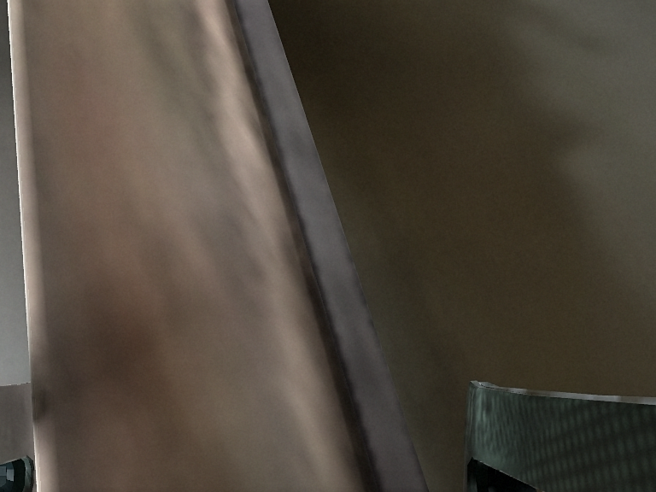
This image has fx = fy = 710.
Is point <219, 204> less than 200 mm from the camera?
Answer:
Yes.
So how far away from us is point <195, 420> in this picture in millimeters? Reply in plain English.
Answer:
The distance between the camera and point <195, 420> comes out to 77 mm.
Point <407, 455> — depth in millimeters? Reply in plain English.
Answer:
The depth at point <407, 455> is 85 mm.
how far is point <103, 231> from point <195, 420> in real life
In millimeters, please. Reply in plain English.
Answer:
From point <195, 420> to point <103, 231> it is 27 mm.
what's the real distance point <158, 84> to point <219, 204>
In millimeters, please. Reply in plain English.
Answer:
Going straight from point <158, 84> to point <219, 204> covers 23 mm.
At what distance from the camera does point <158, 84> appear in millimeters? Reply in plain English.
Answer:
In this image, the depth of point <158, 84> is roughly 103 mm.
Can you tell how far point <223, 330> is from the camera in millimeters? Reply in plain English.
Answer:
Looking through the camera, point <223, 330> is about 84 mm away.
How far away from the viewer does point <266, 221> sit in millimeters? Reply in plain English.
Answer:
In camera coordinates, point <266, 221> has a depth of 95 mm.
